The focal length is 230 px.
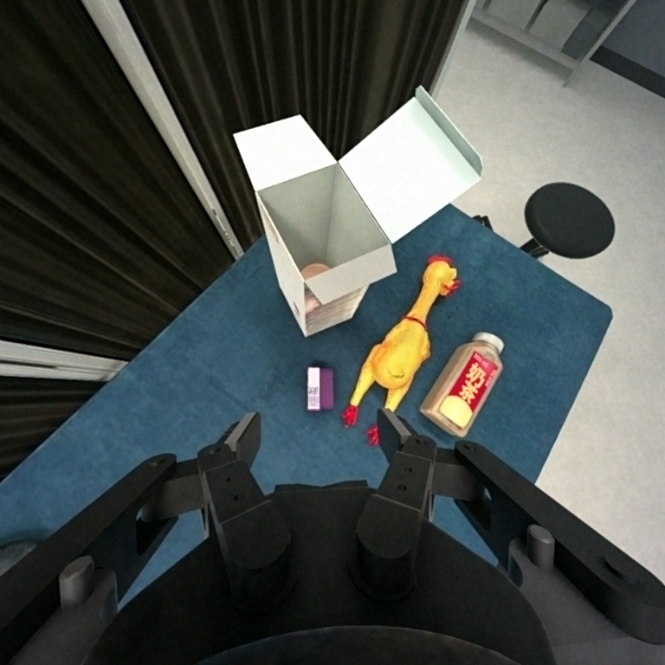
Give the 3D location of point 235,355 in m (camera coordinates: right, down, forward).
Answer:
(-0.156, 0.037, 0.372)

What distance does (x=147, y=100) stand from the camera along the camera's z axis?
390mm

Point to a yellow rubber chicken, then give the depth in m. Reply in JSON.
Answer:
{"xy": [396, 374], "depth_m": 0.323}

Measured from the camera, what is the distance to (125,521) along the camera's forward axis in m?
0.066

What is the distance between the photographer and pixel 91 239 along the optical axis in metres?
0.412

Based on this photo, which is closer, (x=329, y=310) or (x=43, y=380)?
(x=329, y=310)

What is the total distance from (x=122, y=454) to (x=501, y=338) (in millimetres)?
620

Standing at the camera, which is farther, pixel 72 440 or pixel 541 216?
pixel 541 216

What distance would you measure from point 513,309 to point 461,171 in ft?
1.104

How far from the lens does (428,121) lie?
20.1cm

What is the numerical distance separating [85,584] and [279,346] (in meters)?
0.333

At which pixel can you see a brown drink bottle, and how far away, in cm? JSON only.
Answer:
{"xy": [445, 402], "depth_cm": 33.0}

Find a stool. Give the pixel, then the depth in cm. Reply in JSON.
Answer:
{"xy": [585, 229], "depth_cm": 85.0}

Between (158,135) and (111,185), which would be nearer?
(111,185)

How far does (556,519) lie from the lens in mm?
62

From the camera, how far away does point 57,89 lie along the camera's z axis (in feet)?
0.999

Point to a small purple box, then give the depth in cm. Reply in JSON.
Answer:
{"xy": [323, 379], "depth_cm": 34.3}

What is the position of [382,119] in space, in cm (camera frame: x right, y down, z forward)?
(10.6, -45.5, 49.6)

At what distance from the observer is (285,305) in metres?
0.399

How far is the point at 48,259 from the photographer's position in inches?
14.60

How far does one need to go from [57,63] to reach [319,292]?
475 millimetres

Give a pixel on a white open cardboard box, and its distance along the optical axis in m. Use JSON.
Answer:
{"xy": [298, 222], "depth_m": 0.278}
